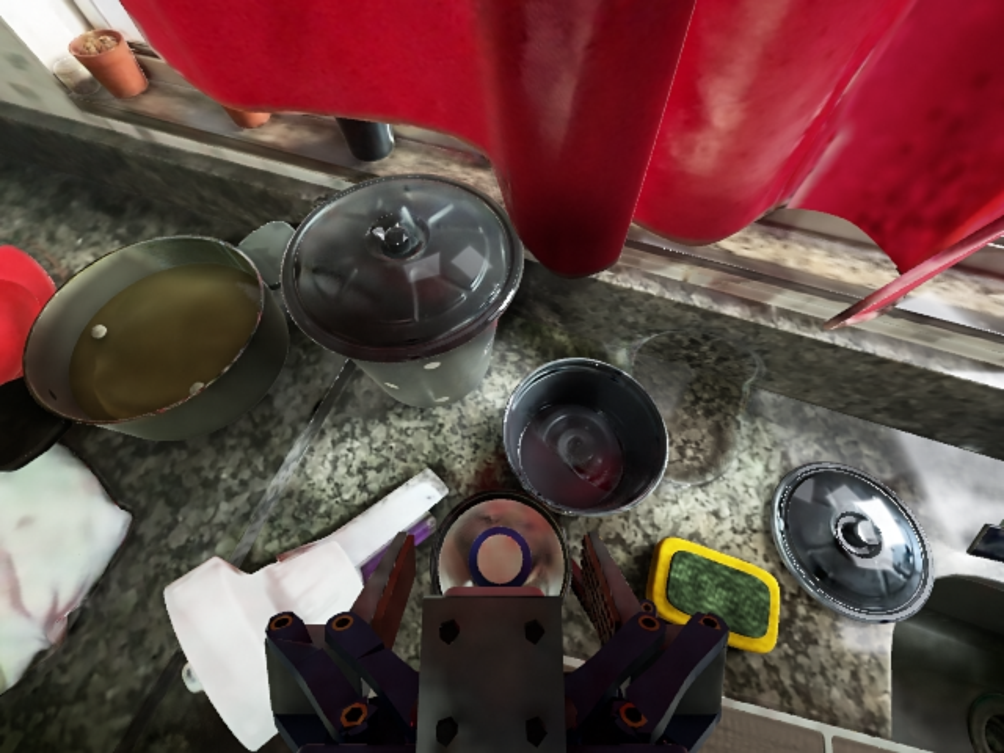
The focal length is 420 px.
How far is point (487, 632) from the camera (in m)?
0.081
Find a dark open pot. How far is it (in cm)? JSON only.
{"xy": [584, 410], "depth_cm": 43.4}
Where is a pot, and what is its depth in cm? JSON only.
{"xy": [206, 339], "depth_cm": 40.7}
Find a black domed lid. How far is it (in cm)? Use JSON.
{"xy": [353, 273], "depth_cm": 30.0}
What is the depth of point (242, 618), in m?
0.257
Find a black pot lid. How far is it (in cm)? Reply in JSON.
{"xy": [818, 535], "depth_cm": 36.9}
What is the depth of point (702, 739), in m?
0.121
